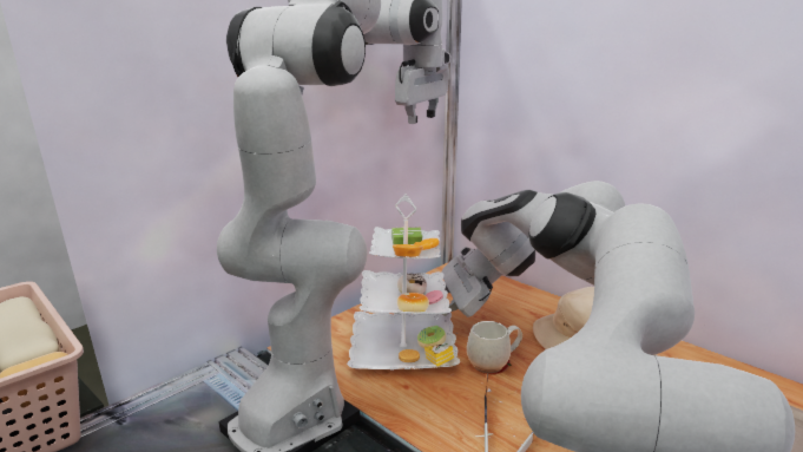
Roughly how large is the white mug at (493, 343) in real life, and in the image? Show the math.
Actual size ≈ 11.4 cm
Endpoints: (487, 372), (498, 323)
Size in the image = √((498 − 487)² + (372 − 323)²) = 50 px
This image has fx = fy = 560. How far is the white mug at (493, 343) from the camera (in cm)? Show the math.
Distance from the camera = focal length × actual size ÷ size in the image = 560 × 11.4 ÷ 50 = 127.7 cm
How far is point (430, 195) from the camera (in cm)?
166.9
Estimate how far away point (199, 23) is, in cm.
104.3
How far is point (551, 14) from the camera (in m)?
1.326
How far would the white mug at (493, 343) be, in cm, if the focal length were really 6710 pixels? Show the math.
Distance from the camera = focal length × actual size ÷ size in the image = 6710 × 11.4 ÷ 50 = 1529.9 cm
